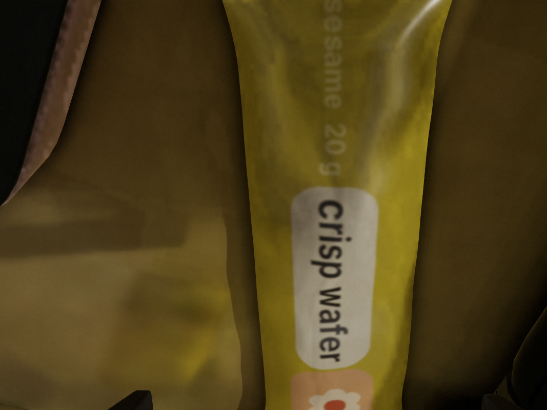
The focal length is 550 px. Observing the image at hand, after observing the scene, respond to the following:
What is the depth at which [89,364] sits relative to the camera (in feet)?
0.616

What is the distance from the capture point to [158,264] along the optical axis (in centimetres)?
16.4

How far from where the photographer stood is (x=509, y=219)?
15.0 cm

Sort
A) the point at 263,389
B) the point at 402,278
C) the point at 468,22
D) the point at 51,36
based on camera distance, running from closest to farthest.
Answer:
the point at 51,36 < the point at 468,22 < the point at 402,278 < the point at 263,389

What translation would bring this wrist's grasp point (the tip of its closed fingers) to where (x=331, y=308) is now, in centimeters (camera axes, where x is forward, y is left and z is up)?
(4.3, -0.8, 1.3)

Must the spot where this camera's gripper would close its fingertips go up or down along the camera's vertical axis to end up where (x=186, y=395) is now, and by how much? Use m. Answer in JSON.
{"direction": "down", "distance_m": 0.025}

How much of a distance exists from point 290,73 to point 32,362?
5.38 inches

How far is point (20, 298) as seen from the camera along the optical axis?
17.4 cm

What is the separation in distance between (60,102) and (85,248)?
0.052 metres

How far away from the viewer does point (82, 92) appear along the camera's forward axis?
0.451 ft

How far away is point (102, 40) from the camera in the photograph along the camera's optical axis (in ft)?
0.428

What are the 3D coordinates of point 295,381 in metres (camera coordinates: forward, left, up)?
(0.166, -0.007, -0.053)

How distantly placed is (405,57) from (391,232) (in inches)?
1.75

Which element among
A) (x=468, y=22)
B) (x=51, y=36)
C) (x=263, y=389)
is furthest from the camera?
(x=263, y=389)

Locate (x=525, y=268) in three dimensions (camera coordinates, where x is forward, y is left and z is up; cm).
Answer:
(15.9, -7.3, -1.9)

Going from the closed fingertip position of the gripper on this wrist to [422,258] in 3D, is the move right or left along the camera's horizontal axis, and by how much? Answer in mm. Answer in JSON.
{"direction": "right", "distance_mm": 35}

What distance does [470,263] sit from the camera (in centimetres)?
15.9

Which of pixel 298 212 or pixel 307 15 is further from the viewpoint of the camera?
pixel 298 212

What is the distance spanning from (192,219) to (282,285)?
31 mm

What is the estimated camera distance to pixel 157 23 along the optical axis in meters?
0.128

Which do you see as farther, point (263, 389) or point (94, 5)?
point (263, 389)

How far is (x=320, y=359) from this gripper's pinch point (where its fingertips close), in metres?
0.051

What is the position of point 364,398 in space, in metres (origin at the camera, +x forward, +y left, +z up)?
(0.169, -0.028, -0.060)

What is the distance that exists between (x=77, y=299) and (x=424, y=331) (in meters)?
0.109

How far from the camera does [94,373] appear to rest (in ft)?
0.623

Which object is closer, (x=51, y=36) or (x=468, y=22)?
(x=51, y=36)
